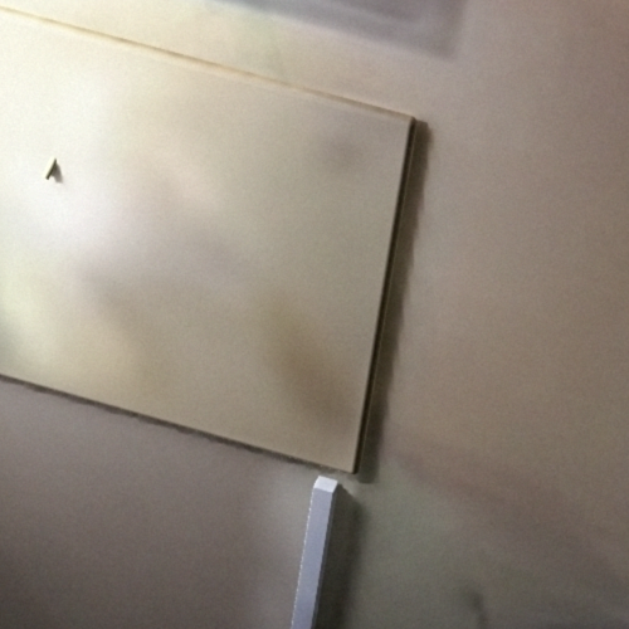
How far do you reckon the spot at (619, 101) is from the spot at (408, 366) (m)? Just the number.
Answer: 0.37
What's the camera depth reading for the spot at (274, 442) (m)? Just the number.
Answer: 3.64
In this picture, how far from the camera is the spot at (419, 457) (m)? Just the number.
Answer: 3.61
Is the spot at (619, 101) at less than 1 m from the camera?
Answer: no
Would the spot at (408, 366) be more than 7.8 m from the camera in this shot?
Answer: no
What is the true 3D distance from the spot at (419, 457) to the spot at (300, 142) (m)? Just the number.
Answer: 0.36
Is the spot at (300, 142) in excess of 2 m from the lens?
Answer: yes
